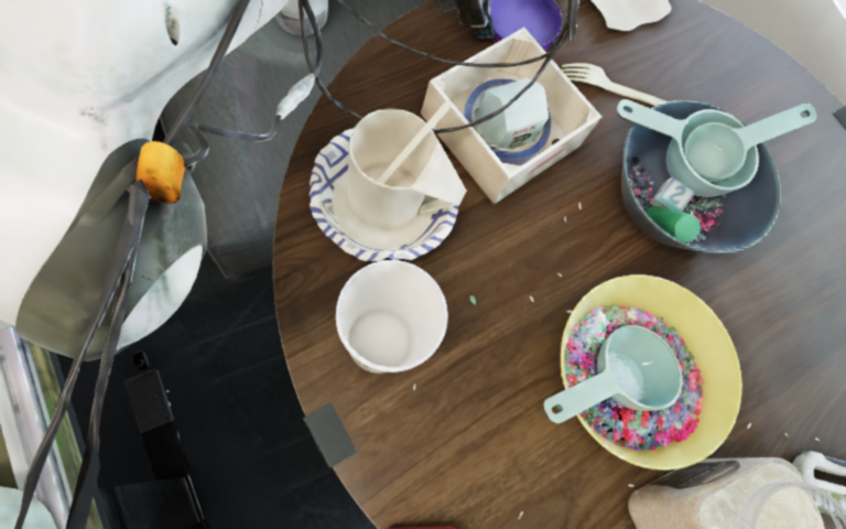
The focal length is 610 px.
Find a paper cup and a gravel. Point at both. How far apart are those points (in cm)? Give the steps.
Paper cup: pixel (413, 326), depth ≈ 56.9 cm
Gravel: pixel (693, 390), depth ≈ 58.5 cm
Difference in the image plane ≈ 27.7 cm
Depth difference = 58.5 - 56.9 = 1.6 cm
Total distance = sqrt(difference in the image plane^2 + depth difference^2) = sqrt(27.7^2 + 1.6^2) = 27.7 cm
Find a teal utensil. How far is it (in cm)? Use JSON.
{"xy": [729, 144], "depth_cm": 66.3}
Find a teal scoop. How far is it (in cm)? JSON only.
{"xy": [637, 373], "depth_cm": 59.6}
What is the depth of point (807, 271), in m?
0.690
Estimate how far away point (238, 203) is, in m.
1.357
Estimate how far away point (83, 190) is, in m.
0.265
